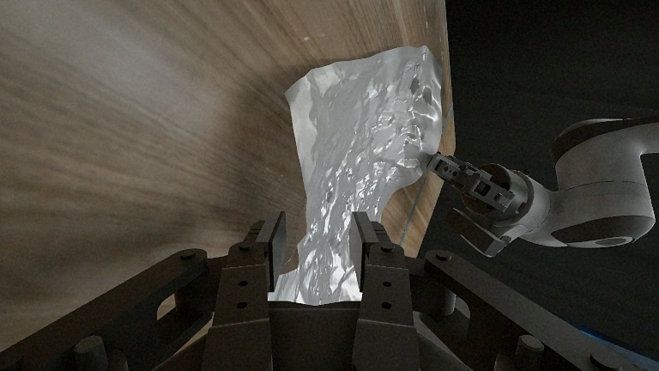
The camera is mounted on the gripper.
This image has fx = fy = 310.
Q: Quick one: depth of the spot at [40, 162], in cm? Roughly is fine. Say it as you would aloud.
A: Ten centimetres.
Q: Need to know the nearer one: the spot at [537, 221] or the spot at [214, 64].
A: The spot at [214, 64].
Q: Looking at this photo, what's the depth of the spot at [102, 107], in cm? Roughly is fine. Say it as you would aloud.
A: Eleven centimetres.
